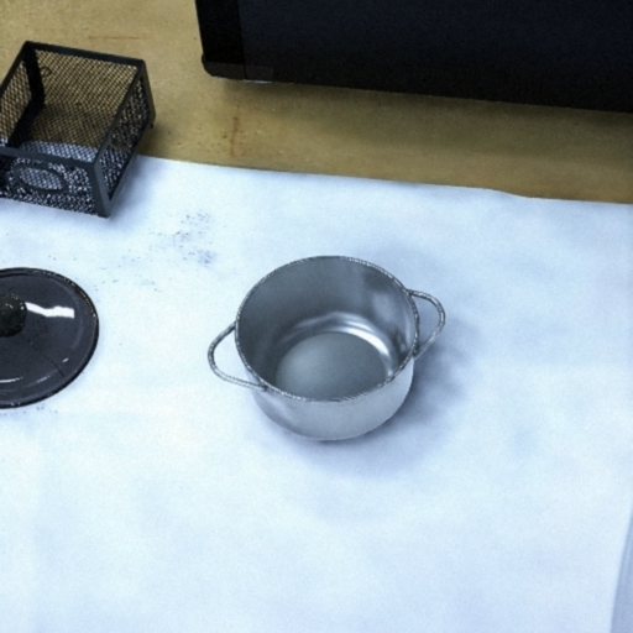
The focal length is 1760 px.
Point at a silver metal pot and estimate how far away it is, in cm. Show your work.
Pixel: (330, 362)
Endpoints: (243, 299), (409, 390)
Apparent size = sqrt((409 - 243)^2 + (390 - 299)^2) = 189 px
Actual size ≈ 12.7 cm
Distance = focal length * actual size / apparent size = 1760 * 12.7 / 189 = 118.3 cm
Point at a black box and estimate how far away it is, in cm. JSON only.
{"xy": [14, 141], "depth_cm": 135.7}
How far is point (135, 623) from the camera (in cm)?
109.9
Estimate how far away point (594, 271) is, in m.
1.25
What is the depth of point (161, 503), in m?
1.15
